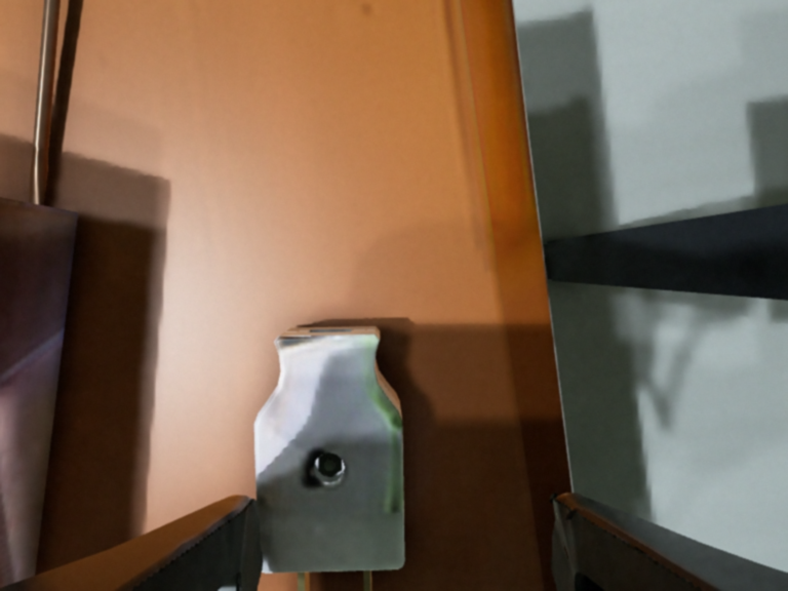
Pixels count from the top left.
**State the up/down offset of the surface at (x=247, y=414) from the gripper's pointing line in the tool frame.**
up 0.010m

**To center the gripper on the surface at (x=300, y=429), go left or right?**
left

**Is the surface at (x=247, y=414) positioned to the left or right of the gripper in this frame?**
left

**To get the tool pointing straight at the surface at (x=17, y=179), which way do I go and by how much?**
left 0.079m, up 0.059m

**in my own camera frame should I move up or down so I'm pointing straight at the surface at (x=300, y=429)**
up

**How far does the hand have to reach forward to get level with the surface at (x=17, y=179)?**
0.030m

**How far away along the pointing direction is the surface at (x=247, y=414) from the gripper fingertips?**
0.024m

